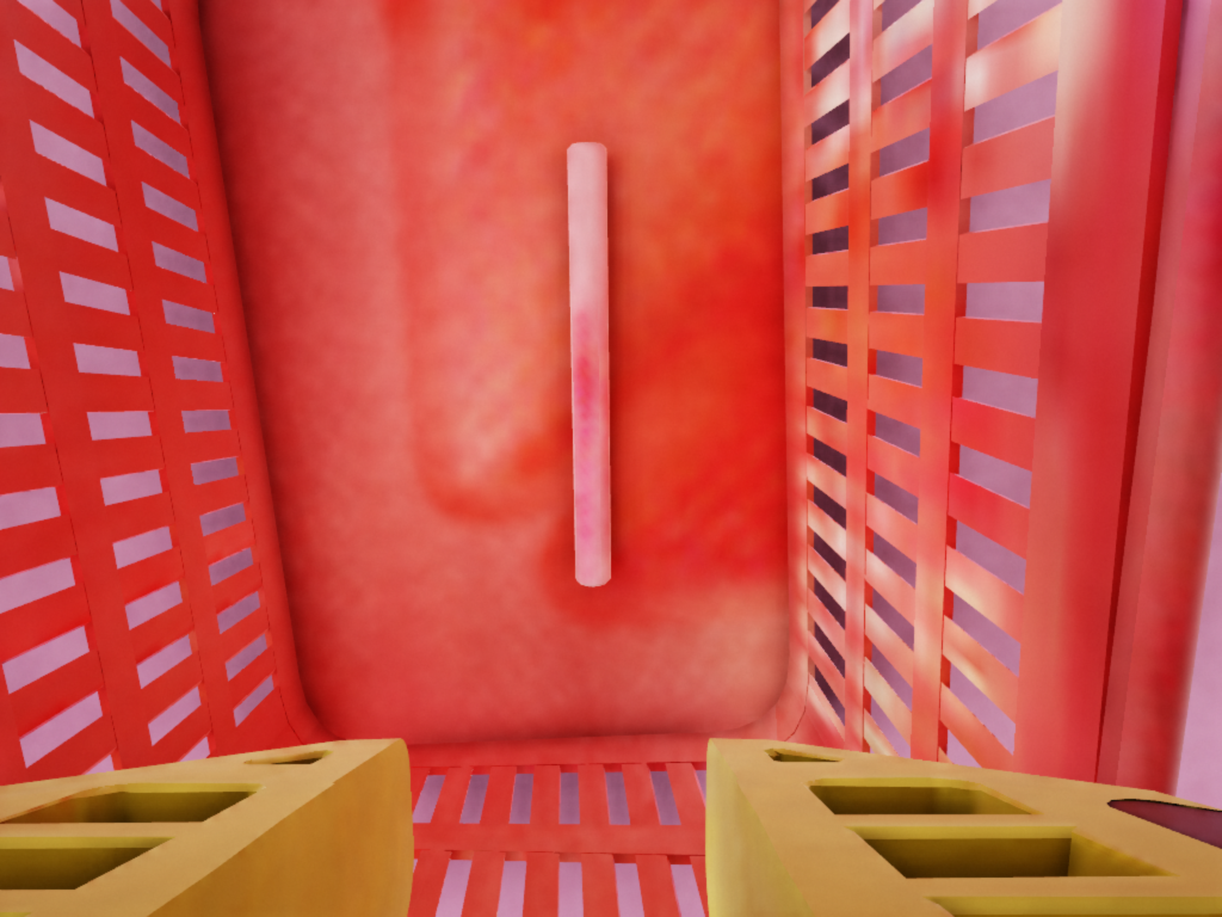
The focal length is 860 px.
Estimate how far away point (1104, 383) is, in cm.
7.9
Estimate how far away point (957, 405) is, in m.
0.105
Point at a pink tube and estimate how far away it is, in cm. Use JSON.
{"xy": [596, 336], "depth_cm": 15.6}
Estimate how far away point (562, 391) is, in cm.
16.8
